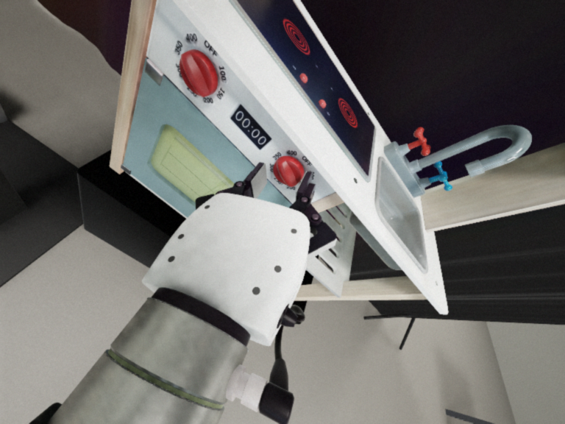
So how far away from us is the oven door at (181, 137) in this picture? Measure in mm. Its depth is about 290 mm.
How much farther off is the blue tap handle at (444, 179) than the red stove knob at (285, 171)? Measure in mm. Close to 126 mm.
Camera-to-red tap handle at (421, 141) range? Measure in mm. It's roughly 352 mm from the lens.
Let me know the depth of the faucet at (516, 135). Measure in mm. 282 mm, roughly.
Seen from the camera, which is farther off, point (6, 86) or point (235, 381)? The more distant is point (6, 86).
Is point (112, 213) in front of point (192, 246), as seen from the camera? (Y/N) N
